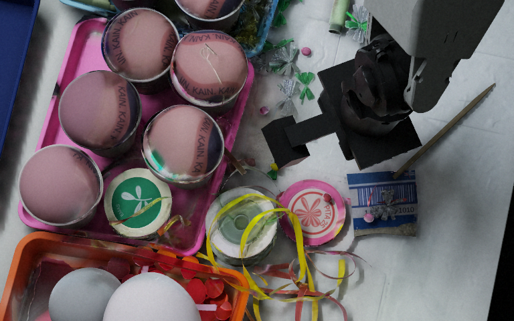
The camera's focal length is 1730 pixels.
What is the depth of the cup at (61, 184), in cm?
166.9
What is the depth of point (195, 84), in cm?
166.4
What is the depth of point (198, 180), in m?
1.665
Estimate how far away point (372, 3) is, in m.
1.501
